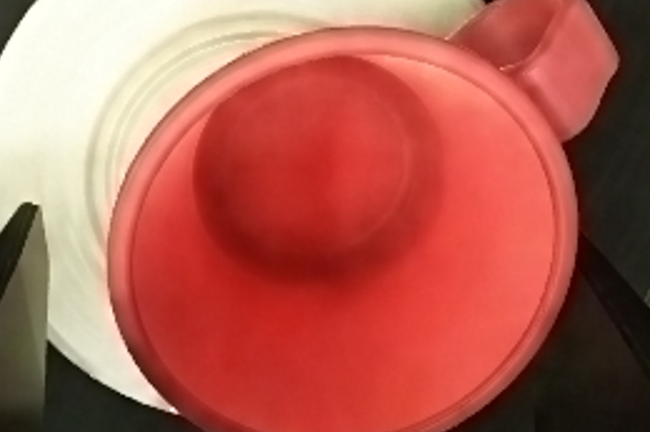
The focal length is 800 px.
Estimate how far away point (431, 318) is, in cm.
11.6
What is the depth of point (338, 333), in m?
0.122
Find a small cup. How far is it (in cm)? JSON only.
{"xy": [428, 191], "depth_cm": 12.9}
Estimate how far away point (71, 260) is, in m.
0.137
